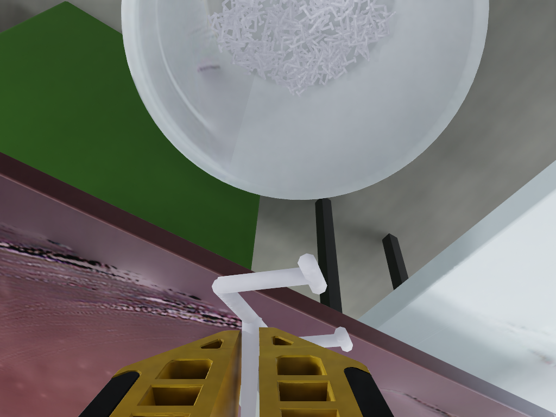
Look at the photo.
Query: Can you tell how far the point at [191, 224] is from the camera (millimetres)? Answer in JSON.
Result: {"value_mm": 583}
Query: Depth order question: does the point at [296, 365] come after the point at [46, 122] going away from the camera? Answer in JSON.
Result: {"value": false}
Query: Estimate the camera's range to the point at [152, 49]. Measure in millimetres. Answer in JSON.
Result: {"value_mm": 566}
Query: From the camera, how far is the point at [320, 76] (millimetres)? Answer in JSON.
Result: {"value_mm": 843}
